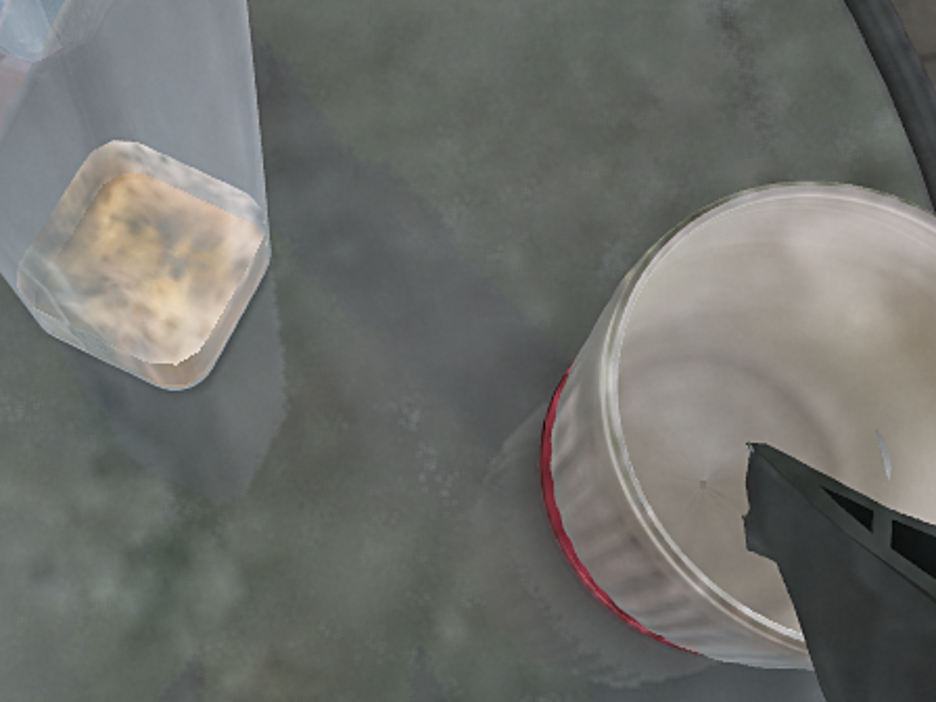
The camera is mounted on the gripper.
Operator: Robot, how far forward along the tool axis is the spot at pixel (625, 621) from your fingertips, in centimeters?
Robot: Around 12.9 centimeters to go.
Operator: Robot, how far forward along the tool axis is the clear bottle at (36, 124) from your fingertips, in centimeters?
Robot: Around 5.4 centimeters to go.
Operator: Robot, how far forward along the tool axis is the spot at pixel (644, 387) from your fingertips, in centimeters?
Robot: Around 15.9 centimeters to go.
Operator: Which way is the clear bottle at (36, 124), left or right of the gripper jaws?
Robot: Pretty sure it's left.
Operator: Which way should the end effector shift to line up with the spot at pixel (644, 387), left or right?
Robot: Confirmed: right.
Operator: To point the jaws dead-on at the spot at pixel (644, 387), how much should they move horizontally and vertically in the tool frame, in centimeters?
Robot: Move the gripper 7.1 centimeters right and 6.3 centimeters down.
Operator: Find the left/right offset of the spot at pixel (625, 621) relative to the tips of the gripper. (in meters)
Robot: From here, 0.064 meters right.
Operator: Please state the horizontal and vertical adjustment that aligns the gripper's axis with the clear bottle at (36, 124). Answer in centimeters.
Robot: Shift 4.0 centimeters left and 2.7 centimeters up.
